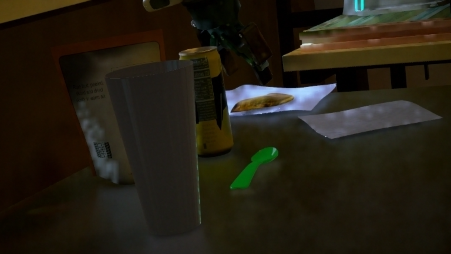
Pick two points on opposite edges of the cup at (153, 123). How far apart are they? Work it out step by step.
Physical size: about 18.9 cm
Edge pixels: (147, 62), (166, 235)
Size in pixels = sqrt((166 - 147)^2 + (235 - 62)^2) = 174 px
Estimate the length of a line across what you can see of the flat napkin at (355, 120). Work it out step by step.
Physical size: about 16.6 cm
Edge pixels: (312, 128), (426, 109)
Size in pixels = sqrt((426 - 312)^2 + (128 - 109)^2) = 116 px
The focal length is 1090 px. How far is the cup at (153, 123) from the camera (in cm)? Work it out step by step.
Distance from the camera = focal length * physical size / size in pixels = 1090 * 18.9 / 174 = 118.4 cm
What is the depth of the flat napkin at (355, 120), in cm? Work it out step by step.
Distance from the camera = focal length * physical size / size in pixels = 1090 * 16.6 / 116 = 156.0 cm
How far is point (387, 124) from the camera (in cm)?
149.6
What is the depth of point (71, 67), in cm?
139.1
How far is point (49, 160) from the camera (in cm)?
239.7
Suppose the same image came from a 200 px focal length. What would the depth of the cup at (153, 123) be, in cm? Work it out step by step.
Distance from the camera = focal length * physical size / size in pixels = 200 * 18.9 / 174 = 21.7 cm
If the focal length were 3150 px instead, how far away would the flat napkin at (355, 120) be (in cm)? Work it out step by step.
Distance from the camera = focal length * physical size / size in pixels = 3150 * 16.6 / 116 = 450.8 cm
